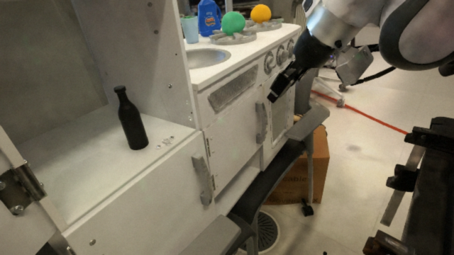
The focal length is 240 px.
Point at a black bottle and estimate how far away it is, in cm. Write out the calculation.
Location: (131, 122)
Edges: (121, 92), (140, 149)
Size in pixels = sqrt((140 - 121)**2 + (149 - 92)**2) = 60 px
Physical size ~ 9.8 cm
Depth = focal length * physical size / size in pixels = 240 * 9.8 / 60 = 39.2 cm
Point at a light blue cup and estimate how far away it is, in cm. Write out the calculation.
Location: (193, 39)
Edges: (188, 18), (191, 43)
Size in pixels = sqrt((191 - 188)**2 + (43 - 18)**2) = 25 px
Physical size ~ 6.6 cm
Depth = focal length * physical size / size in pixels = 240 * 6.6 / 25 = 63.4 cm
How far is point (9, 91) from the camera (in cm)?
43.0
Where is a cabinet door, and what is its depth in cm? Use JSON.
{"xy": [238, 146], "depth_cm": 58.5}
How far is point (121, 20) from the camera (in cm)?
41.8
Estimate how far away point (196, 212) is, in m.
0.493
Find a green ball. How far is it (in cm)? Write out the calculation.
Location: (229, 20)
Edges: (221, 23), (245, 23)
Size in pixels = 245 - 221 = 24 px
Physical size ~ 6.3 cm
Depth = focal length * physical size / size in pixels = 240 * 6.3 / 24 = 63.0 cm
